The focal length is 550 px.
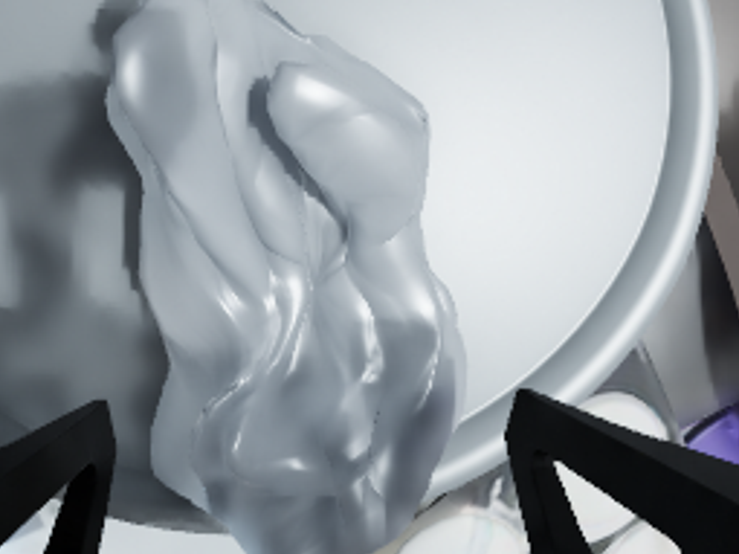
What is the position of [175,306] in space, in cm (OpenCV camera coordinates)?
(-5.0, 0.7, 13.7)

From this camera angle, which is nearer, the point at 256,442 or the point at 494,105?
the point at 256,442

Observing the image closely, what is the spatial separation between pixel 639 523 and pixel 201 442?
42.4 centimetres

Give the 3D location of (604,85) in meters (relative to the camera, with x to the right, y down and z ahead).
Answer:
(0.090, -0.073, 0.190)

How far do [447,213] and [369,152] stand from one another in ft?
0.255

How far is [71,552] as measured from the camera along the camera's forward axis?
0.271ft

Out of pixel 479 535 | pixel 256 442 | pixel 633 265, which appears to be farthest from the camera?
pixel 479 535

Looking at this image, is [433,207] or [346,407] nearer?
[346,407]

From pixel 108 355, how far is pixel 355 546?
10.5 centimetres

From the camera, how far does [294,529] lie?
0.130m

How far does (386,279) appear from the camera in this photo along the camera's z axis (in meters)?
0.133

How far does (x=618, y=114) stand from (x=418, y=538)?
31.0cm

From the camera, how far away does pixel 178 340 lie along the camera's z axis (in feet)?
0.461

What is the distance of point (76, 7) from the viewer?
15.3 cm

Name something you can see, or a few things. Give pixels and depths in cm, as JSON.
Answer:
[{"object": "crumpled foil", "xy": [308, 210], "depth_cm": 13.2}]

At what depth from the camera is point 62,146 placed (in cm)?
15.8

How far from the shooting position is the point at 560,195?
0.629 feet

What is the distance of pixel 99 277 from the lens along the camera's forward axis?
6.52 inches
